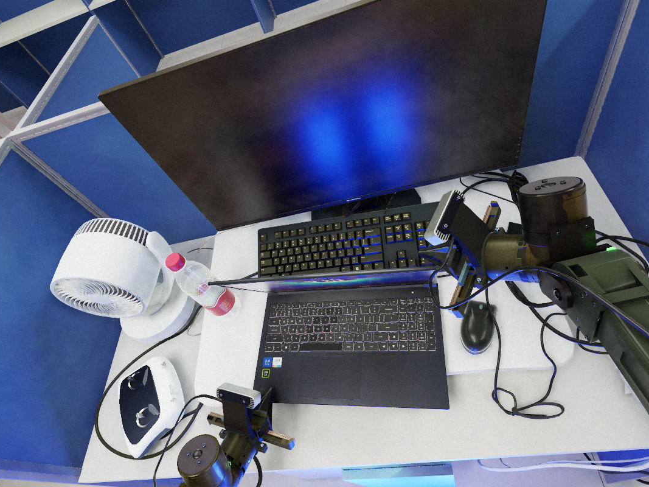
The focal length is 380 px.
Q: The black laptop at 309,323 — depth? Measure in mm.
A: 772
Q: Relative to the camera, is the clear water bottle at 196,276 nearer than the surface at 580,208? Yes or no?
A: No
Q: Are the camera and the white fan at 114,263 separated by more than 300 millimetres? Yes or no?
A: Yes
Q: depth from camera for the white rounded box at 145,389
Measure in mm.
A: 811
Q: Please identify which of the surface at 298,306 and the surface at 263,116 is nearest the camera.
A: surface at 263,116
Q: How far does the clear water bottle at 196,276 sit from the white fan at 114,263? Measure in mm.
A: 188
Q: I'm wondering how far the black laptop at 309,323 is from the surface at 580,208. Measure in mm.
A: 518
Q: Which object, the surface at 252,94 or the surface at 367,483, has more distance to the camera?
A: surface at 367,483
